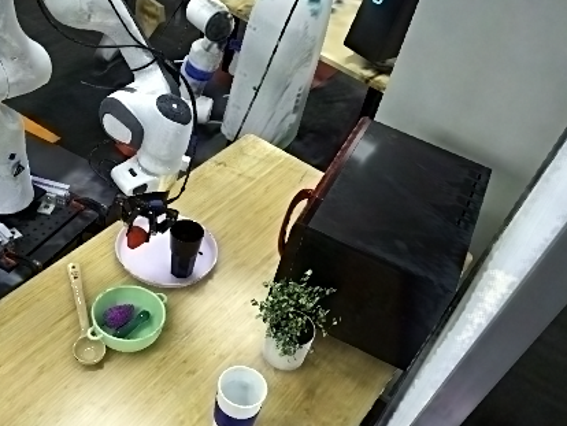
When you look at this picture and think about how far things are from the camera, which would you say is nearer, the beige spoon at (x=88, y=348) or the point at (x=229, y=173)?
The beige spoon at (x=88, y=348)
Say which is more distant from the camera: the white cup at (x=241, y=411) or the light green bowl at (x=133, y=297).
The light green bowl
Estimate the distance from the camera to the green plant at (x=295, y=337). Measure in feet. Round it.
4ft
